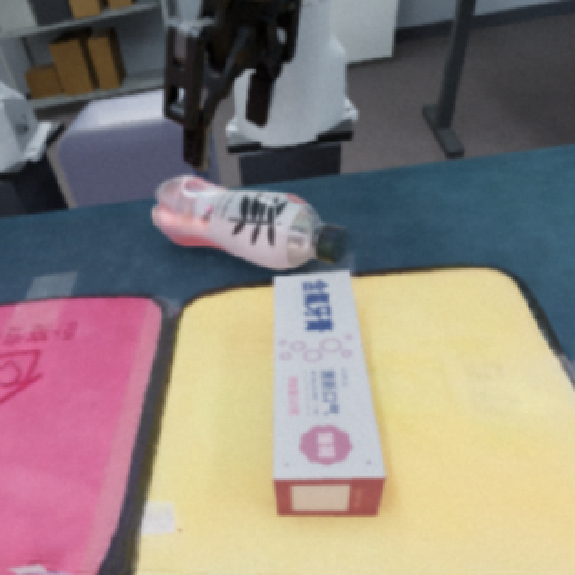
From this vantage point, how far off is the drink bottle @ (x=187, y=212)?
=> About 497 mm
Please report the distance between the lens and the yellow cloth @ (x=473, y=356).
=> About 368 mm
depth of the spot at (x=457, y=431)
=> About 311 mm
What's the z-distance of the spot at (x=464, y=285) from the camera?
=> About 441 mm
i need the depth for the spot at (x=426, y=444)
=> About 302 mm
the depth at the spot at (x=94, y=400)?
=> About 345 mm
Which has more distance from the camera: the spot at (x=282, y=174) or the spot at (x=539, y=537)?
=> The spot at (x=282, y=174)
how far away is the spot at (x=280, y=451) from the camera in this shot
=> About 250 mm
